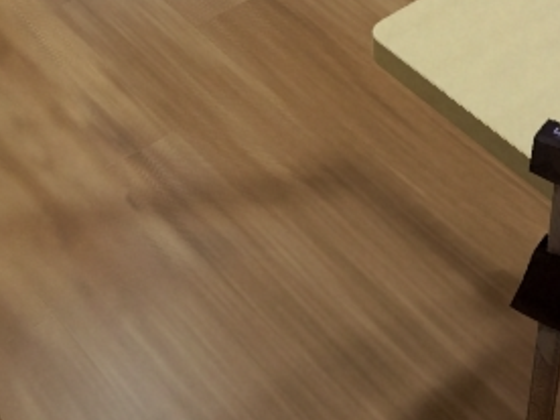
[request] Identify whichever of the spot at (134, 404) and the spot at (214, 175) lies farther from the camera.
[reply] The spot at (214, 175)
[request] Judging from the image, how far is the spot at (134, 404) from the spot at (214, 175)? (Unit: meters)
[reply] Approximately 0.39 m
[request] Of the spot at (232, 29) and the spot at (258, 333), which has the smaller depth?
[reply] The spot at (258, 333)
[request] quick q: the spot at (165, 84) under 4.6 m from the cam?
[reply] Yes
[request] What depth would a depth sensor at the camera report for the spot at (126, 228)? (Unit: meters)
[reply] Approximately 1.86 m
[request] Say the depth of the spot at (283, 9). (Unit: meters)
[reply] Approximately 2.17 m
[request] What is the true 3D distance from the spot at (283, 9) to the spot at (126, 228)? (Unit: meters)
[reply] Approximately 0.51 m
